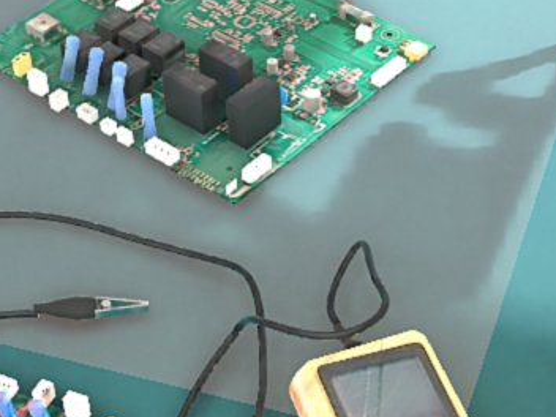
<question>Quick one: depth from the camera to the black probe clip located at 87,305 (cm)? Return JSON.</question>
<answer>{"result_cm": 72.4}</answer>
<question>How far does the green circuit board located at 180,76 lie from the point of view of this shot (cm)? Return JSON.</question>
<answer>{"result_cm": 81.4}</answer>
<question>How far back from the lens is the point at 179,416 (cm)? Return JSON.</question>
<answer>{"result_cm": 67.9}</answer>
